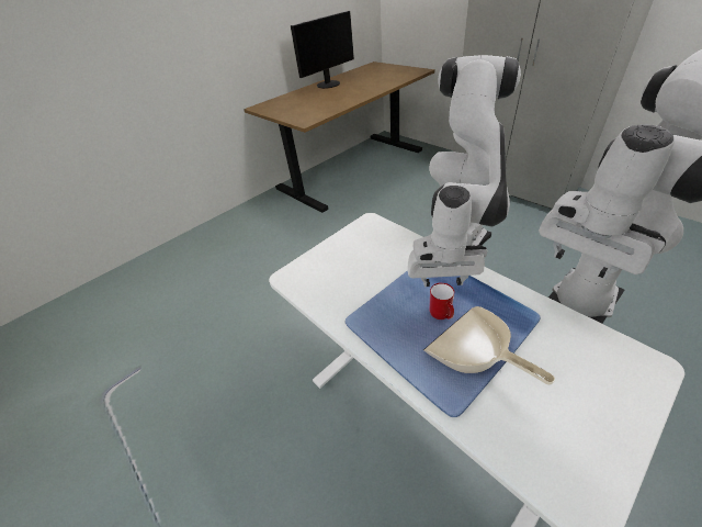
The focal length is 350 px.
Does the gap between the lens and the red cup at (440,292) exceed 2.2 m?
a) No
b) Yes
a
Is the distance from the camera to point (476,111) greater than the distance to the beige dustpan at (483,333)?
a) Yes
b) No
b
Where along the depth axis is point (218,259), counting from the camera?
a) 1.57 m
b) 2.55 m
b
